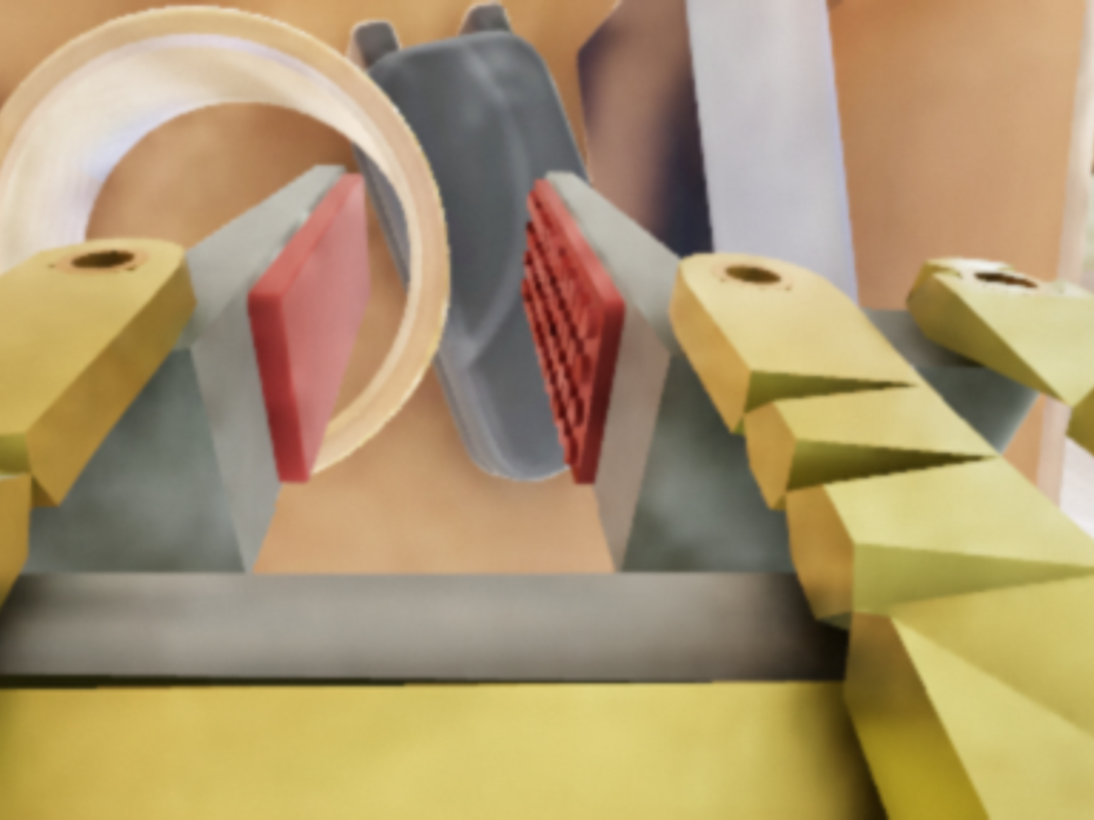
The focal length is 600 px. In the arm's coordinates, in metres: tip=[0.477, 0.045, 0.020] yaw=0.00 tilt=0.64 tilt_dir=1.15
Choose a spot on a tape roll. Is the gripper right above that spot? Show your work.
Tape roll: at (61, 106)
Spot straight below the gripper: (438, 250)
Offset right in the image ~ -0.064 m
Offset up in the image ~ 0.024 m
Image right, in the arm's axes = (cos(yaw), sin(yaw)) = (cos(0.00), sin(0.00)) = (1.000, 0.000)
Image up, in the arm's axes = (-sin(yaw), cos(yaw)) = (0.000, 1.000)
Move = offset right * image right + offset up * image up = -0.064 * (1.000, 0.000) + 0.024 * (0.000, 1.000) = (-0.064, 0.024) m
Goal = tip + move = (0.477, 0.045) + (-0.064, 0.024) = (0.413, 0.069) m
Length of the move = sqrt((-0.064)**2 + 0.024**2) = 0.068 m
Lined up (within 0.02 m)? 0.068 >= 0.02, so no
